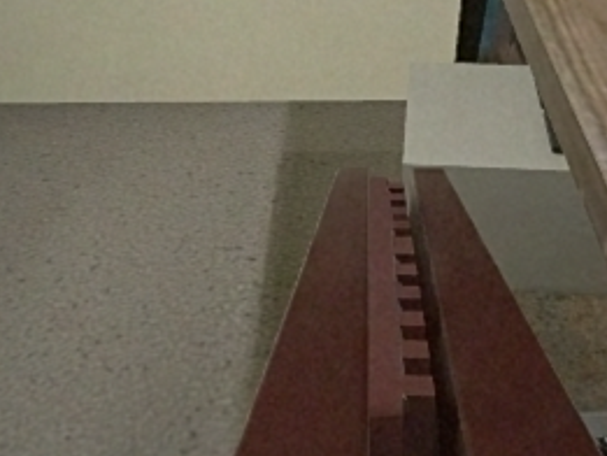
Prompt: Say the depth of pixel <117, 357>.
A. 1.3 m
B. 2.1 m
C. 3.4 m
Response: A

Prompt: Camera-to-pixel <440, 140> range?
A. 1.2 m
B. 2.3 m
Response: A

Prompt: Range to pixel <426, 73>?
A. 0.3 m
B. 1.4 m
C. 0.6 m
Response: B

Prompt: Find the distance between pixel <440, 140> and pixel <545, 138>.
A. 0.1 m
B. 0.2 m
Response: B

